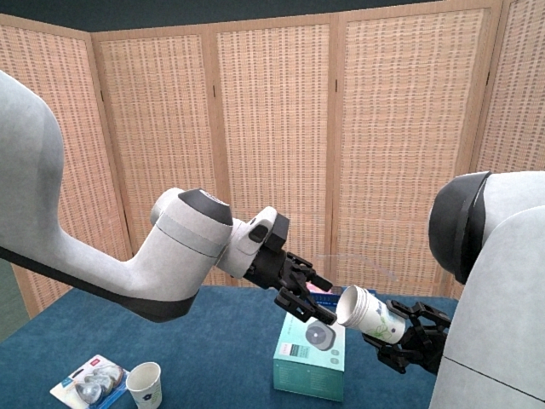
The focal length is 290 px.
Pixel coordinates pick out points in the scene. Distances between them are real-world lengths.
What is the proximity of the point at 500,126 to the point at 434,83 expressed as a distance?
262 mm

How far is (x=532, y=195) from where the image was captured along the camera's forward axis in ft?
0.705

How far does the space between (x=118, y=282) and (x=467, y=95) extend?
122.0 cm

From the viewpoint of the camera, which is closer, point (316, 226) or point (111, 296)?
point (111, 296)

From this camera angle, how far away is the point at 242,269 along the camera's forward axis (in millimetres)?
460

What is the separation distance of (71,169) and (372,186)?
4.121 feet

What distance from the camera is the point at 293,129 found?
4.000ft

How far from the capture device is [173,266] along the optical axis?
0.357 m

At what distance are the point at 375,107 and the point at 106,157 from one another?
1.201 meters

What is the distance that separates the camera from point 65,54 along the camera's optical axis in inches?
44.91

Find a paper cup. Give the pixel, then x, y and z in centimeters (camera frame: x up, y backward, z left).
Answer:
[149, 375], at (-40.2, -68.6, 29.0)

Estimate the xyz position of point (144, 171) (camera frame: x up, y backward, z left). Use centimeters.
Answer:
(15.7, -138.9, 61.2)

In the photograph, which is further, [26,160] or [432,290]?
[432,290]

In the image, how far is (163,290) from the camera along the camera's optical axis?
1.166ft

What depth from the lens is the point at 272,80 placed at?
117.2 cm

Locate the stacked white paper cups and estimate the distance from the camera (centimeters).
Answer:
(387, 325), 48.3 centimeters

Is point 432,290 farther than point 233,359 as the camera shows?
Yes

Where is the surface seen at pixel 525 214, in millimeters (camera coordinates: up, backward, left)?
(-6, -164, -143)

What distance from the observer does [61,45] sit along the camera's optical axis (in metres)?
1.123
